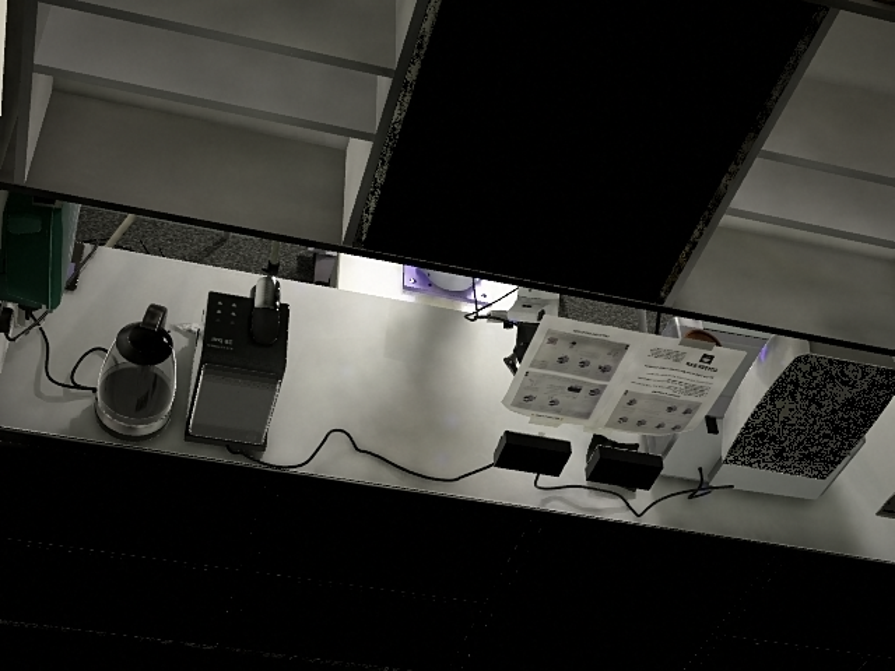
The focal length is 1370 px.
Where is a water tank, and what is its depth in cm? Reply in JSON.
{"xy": [238, 400], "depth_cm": 282.6}
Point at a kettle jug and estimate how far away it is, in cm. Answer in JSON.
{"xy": [134, 390], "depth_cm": 277.5}
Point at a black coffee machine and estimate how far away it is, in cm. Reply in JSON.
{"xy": [239, 320], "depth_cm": 286.9}
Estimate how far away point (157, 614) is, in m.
3.355
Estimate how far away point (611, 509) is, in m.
3.120
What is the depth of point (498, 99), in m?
2.230
